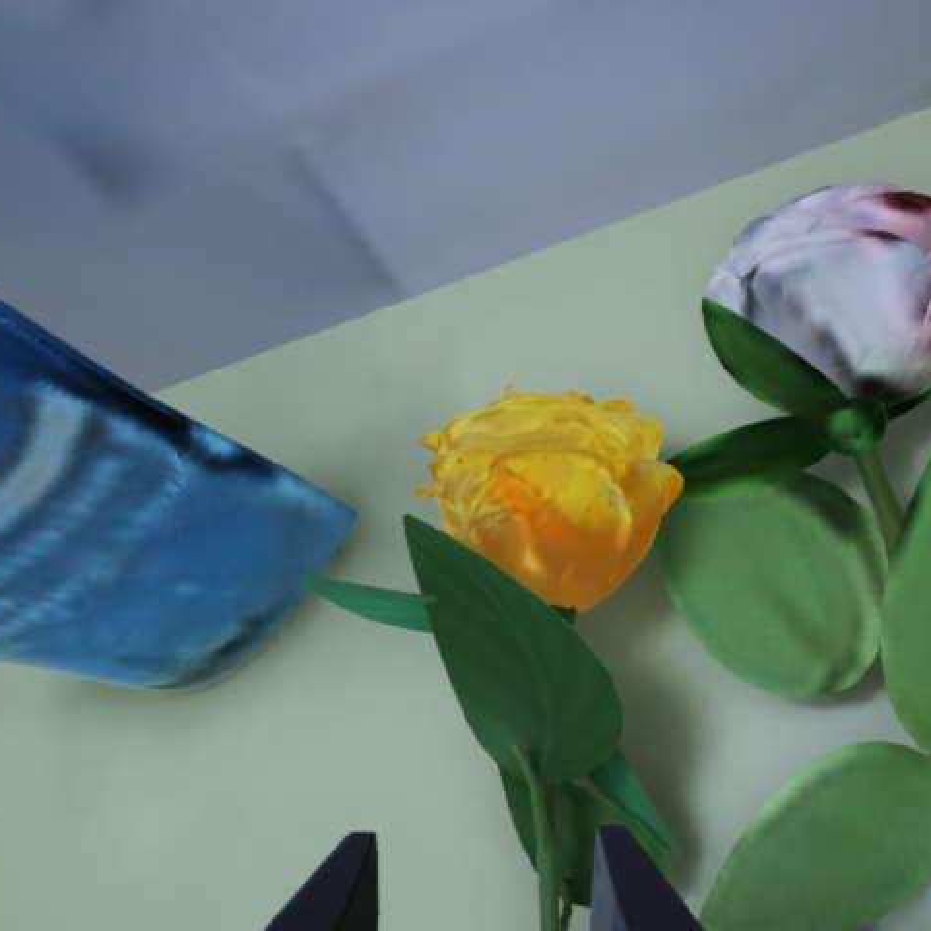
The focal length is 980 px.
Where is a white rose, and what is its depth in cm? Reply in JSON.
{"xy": [889, 284], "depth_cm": 16.2}
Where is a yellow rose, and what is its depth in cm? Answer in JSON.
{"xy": [528, 573], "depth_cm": 17.5}
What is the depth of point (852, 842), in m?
0.164
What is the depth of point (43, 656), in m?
0.236
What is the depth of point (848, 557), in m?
0.173
